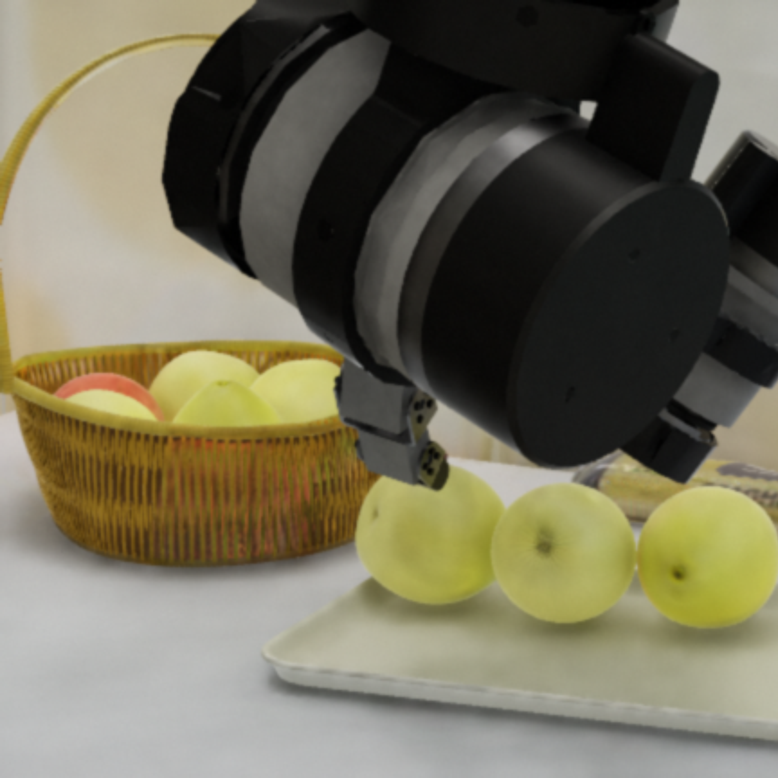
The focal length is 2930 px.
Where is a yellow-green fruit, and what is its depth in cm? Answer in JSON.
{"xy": [588, 544], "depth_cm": 149.1}
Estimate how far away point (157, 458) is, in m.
1.609
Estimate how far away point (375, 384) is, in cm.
137.4
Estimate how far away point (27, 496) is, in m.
1.786
